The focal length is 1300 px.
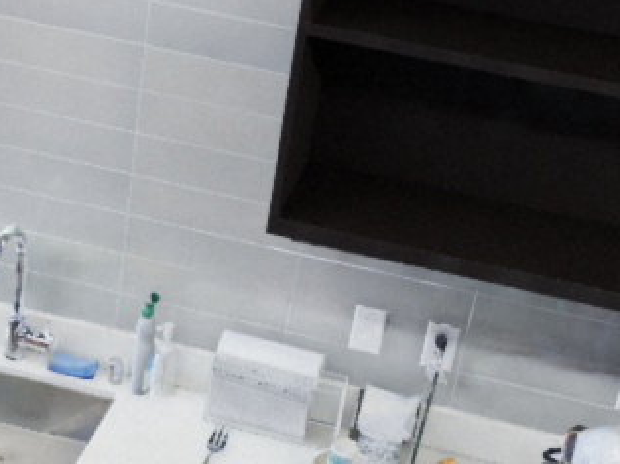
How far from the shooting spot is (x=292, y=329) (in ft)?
9.920

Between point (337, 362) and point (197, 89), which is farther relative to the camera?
point (337, 362)

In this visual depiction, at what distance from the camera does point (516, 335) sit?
115.04 inches

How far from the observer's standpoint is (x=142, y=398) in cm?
305.7

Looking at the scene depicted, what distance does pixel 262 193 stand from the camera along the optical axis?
289.7cm

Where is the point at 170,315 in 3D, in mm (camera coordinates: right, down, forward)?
(-330, 197, 3071)

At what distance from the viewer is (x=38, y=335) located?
308.0 cm

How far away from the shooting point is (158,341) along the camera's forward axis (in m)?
3.096

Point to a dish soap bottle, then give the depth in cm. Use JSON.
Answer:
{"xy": [136, 384], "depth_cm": 304.5}

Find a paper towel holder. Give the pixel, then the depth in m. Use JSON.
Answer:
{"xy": [310, 425], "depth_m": 2.961}

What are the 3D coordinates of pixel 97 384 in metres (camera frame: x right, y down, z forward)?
(-0.503, 0.361, 3.078)

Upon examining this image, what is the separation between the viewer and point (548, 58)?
2.393 metres

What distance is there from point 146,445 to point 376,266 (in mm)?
648

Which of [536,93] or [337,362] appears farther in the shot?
[337,362]

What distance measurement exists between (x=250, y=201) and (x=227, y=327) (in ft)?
1.087

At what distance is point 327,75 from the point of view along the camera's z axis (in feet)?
9.000

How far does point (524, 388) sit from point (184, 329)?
80.0cm

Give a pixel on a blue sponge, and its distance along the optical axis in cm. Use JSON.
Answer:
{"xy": [58, 360], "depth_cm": 311.0}

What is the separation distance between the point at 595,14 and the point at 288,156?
2.221ft
